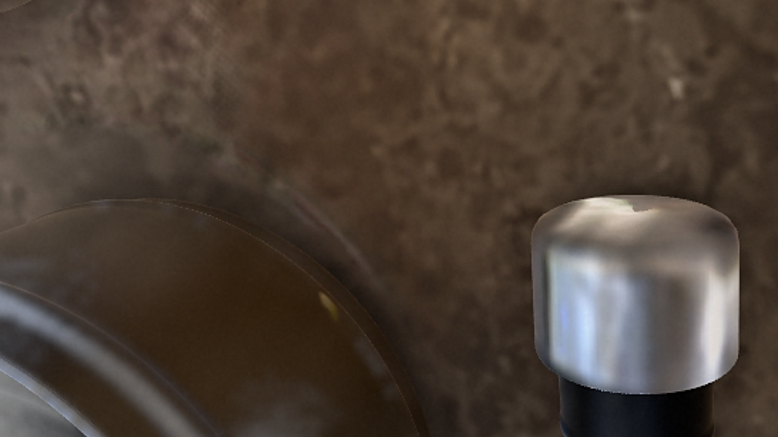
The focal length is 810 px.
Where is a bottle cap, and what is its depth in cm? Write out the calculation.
Location: (671, 276)
Edge pixels: (534, 342), (738, 342)
Apparent size = 738 - 534 = 204 px
Actual size ≈ 3.5 cm
Depth = focal length × actual size / apparent size = 810 × 3.5 / 204 = 13.9 cm
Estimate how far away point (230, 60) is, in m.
0.182
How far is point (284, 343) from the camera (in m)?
0.153
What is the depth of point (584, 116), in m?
0.162
